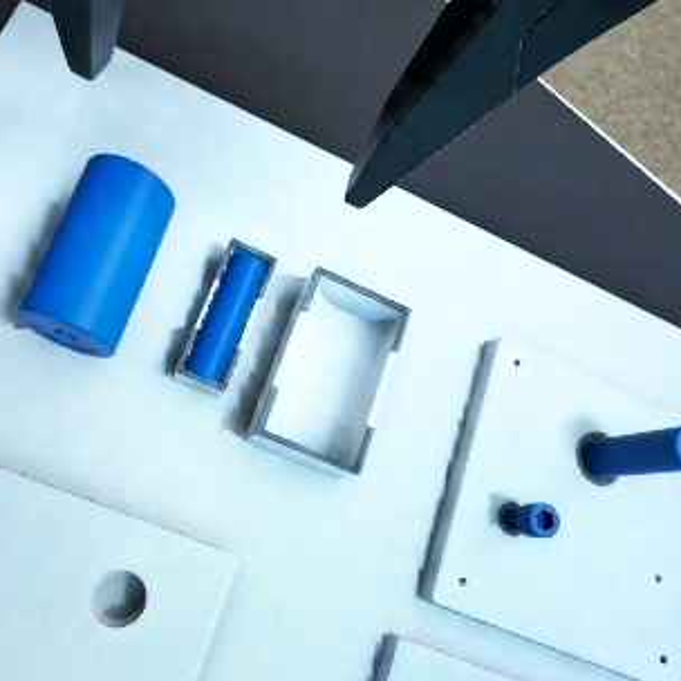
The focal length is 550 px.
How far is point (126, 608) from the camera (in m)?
0.181
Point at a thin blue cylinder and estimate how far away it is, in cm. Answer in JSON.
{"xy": [222, 334], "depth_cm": 19.2}
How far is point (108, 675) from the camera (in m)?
0.164
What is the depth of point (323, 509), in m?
0.203
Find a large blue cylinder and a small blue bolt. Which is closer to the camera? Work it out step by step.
Large blue cylinder: at (72, 274), depth ~ 16.5 cm
Small blue bolt: at (540, 525), depth ~ 19.8 cm
Compare the depths: 16.5 < 19.8
Closer to the camera: large blue cylinder
